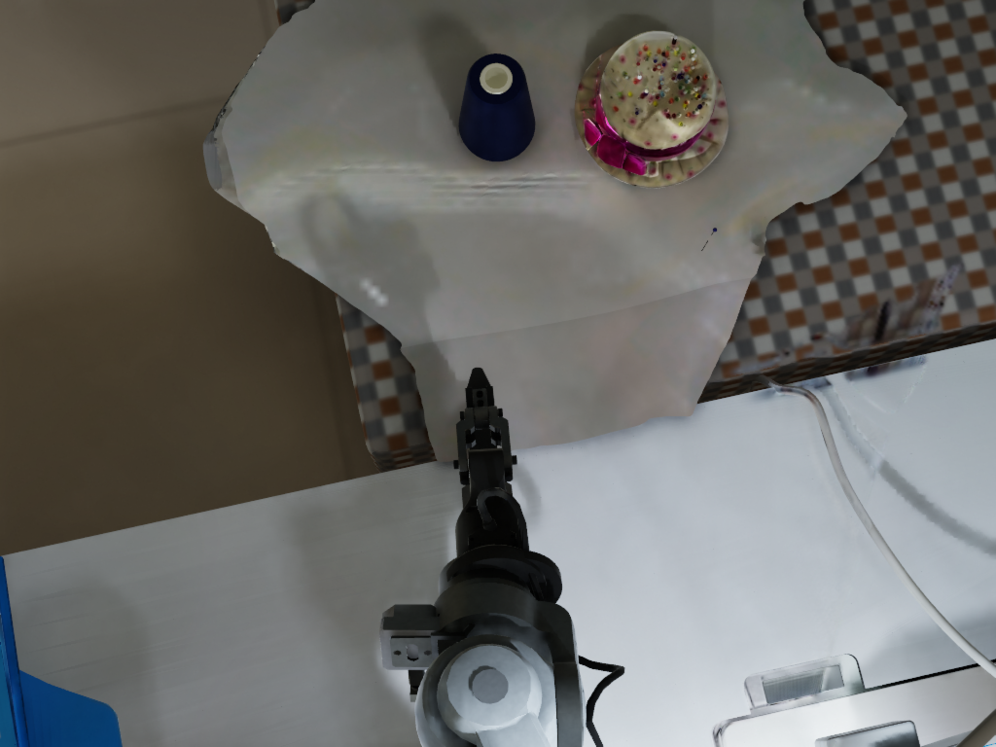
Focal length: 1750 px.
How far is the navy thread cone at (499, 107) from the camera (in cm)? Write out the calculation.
True size ≈ 5.4 cm
Endpoints: (461, 107), (532, 107)
Size in the image = 532 - 461 = 71 px
Depth = focal length * true size / size in the image = 1750 * 5.4 / 71 = 133.1 cm
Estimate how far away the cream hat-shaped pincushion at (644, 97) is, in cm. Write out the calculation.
True size ≈ 12.0 cm
Endpoints: (618, 44), (686, 180)
Size in the image = sqrt((686 - 618)^2 + (180 - 44)^2) = 152 px
Depth = focal length * true size / size in the image = 1750 * 12.0 / 152 = 138.2 cm
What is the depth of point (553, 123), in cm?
138.9
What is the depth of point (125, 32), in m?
2.26
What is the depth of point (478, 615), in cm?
112.1
